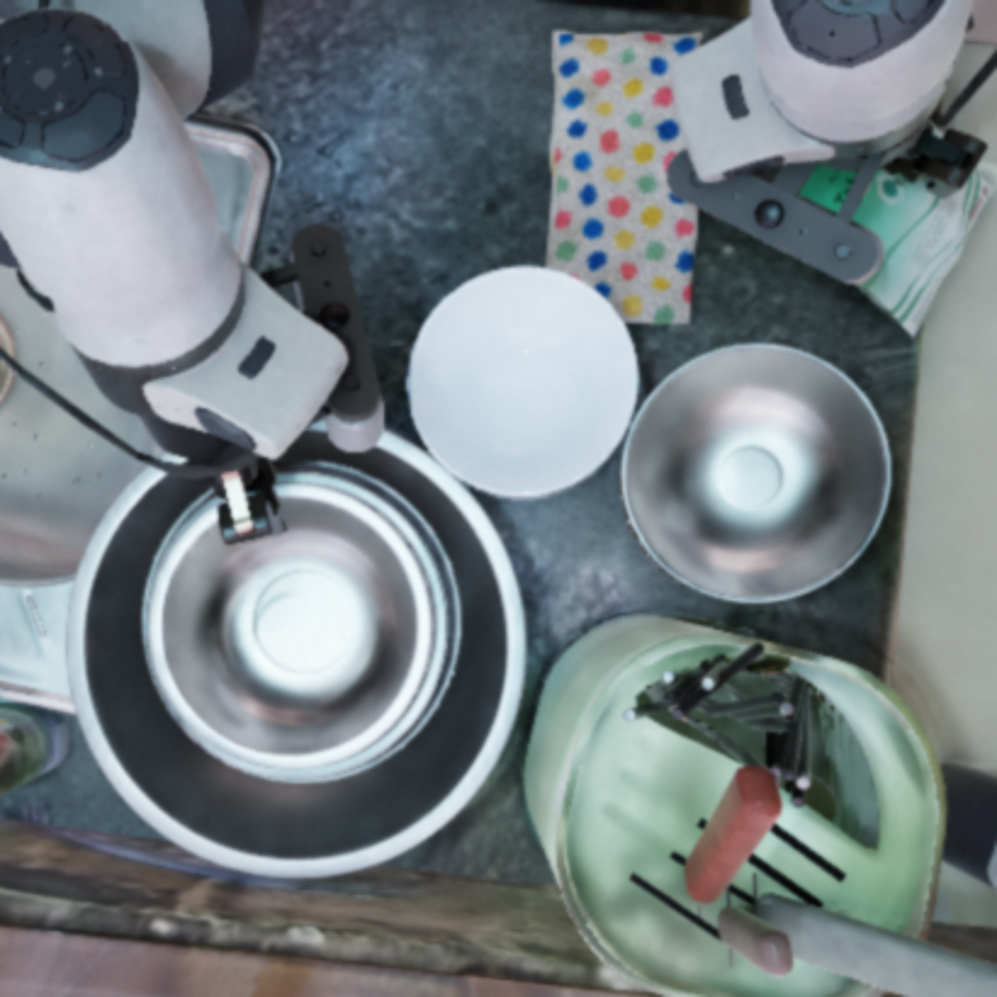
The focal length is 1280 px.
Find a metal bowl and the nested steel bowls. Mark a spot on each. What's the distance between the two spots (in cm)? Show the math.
Metal bowl: pixel (407, 723), depth ≈ 77.7 cm
Nested steel bowls: pixel (261, 628), depth ≈ 84.5 cm
Gap in the image plane ≈ 10.9 cm
Depth gap = 84.5 - 77.7 = 6.8 cm
Total distance = √(gap in the image plane² + depth gap²) = √(10.9² + 6.8²) = 12.8 cm
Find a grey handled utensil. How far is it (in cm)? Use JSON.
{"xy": [876, 949], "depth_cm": 59.9}
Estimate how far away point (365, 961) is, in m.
0.70
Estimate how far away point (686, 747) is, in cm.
64.9
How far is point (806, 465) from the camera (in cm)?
79.0
